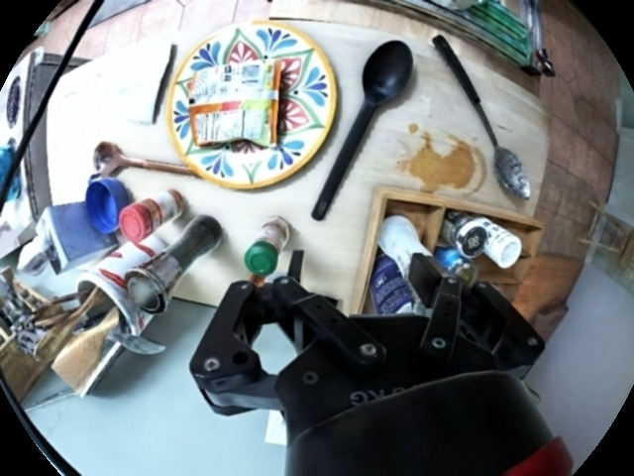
1. Distance between the white paper towel at (135, 82) and the green capped jar at (276, 227) please
Approximately 37.3 cm
2. How far from the camera would you say the wooden spatula at (90, 356) is?
Approximately 21.7 cm
3. The white paper towel at (135, 82) — depth?
Approximately 27.3 cm
4. Camera distance of the black spoon at (379, 67)?
Approximately 28.0 cm
5. What is the depth value of the food packet at (214, 98)?
Approximately 27.8 cm
6. How far away from the viewer does the green capped jar at (276, 227) sit?
Approximately 34.1 cm
